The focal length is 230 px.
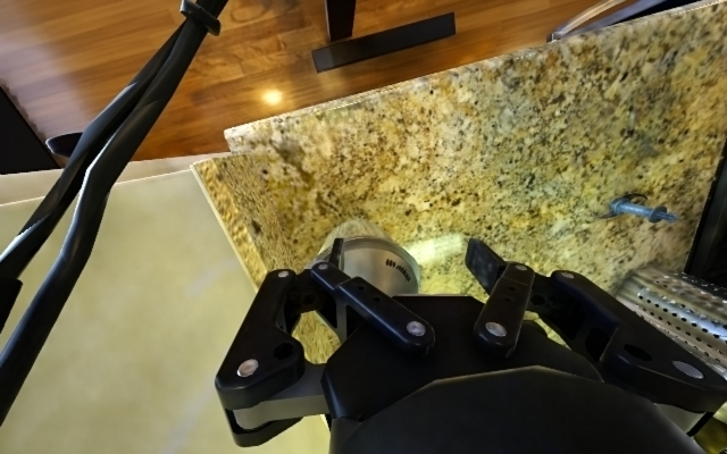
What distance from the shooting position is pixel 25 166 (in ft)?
3.439

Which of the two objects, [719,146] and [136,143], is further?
[719,146]

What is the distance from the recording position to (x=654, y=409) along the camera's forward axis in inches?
1.52

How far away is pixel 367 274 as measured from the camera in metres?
0.231

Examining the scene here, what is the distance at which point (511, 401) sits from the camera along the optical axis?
0.035 meters

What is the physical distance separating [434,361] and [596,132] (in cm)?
47.9

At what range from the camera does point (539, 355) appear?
7.1cm

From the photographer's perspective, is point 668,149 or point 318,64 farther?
point 318,64

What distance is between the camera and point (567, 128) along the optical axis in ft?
1.132

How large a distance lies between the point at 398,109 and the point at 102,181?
12.47 inches

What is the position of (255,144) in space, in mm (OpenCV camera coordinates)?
(-147, -111, 308)

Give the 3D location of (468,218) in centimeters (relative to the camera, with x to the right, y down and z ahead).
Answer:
(17.5, -1.4, 38.1)

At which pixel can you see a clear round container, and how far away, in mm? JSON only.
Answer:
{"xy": [353, 225], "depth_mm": 315}

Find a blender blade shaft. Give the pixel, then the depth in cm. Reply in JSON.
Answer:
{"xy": [620, 202], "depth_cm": 38.7}

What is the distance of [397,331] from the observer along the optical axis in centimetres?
7.1

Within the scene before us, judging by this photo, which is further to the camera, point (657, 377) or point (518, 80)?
point (518, 80)

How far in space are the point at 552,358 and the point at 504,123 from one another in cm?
35.7

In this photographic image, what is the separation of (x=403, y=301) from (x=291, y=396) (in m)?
0.051

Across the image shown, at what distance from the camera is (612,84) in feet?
1.080
